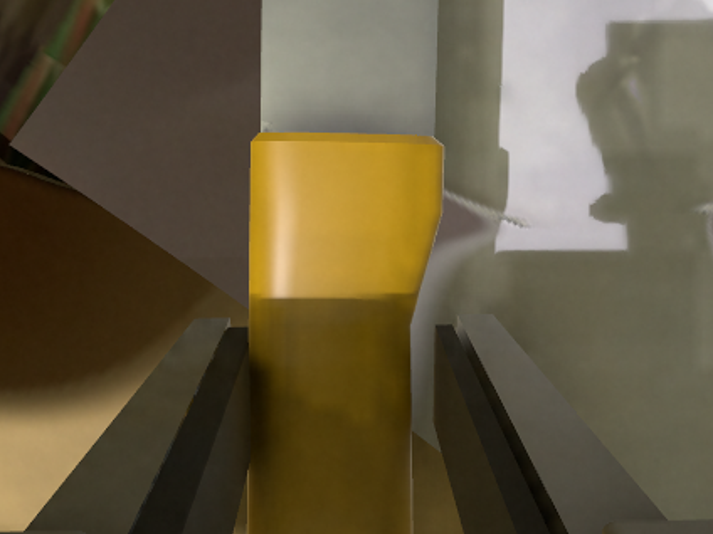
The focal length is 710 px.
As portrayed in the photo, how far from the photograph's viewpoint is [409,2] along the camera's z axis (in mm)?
74

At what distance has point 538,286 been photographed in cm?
11.2

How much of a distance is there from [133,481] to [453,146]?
76mm

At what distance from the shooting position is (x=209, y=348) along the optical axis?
0.072m

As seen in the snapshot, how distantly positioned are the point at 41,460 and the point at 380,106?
0.085 m

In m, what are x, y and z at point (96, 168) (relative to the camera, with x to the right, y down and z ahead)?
(-0.039, -0.015, 0.105)

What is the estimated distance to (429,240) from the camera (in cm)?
7.3

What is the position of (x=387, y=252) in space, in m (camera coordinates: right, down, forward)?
(0.003, -0.001, 0.072)

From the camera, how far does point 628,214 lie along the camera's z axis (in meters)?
0.112

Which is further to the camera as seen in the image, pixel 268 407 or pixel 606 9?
pixel 606 9

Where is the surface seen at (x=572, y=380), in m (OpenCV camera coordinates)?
(0.035, 0.018, 0.114)

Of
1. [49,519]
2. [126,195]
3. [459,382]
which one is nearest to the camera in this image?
[49,519]

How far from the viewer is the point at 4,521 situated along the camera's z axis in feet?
0.387

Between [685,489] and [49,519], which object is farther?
[685,489]

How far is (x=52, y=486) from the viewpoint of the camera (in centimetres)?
11.7

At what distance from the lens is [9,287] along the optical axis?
0.370 ft

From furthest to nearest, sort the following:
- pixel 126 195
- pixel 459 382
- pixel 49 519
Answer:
pixel 126 195
pixel 459 382
pixel 49 519

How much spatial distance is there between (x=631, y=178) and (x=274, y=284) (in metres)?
0.067

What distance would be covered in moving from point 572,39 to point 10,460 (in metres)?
0.113

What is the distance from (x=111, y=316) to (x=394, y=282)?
0.060 metres

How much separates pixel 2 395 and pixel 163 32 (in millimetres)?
64

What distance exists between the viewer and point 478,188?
4.35 inches
